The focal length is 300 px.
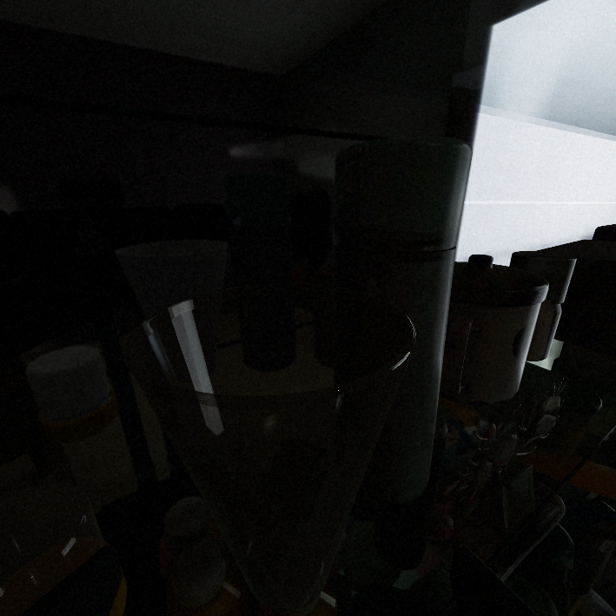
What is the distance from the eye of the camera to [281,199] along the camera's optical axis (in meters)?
0.217

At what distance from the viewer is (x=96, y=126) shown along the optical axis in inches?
6.00

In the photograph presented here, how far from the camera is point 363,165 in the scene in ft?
0.425

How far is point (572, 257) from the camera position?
0.321 meters

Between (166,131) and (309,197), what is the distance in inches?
4.01

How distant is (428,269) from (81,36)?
19.6 centimetres

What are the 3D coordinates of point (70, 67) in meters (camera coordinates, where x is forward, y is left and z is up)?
(0.142, 0.113, 0.114)

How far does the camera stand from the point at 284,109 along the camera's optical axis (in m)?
0.200

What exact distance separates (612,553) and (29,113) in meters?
1.001

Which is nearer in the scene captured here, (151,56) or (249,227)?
(151,56)

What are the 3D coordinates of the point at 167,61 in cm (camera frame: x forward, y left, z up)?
(16.0, 7.5, 13.2)

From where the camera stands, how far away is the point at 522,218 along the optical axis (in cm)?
40.3

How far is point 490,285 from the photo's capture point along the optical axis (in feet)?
0.792

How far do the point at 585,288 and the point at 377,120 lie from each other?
33.2 cm

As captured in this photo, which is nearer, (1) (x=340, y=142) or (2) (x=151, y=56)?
(2) (x=151, y=56)

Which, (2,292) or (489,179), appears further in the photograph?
(489,179)

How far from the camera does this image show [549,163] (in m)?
0.400
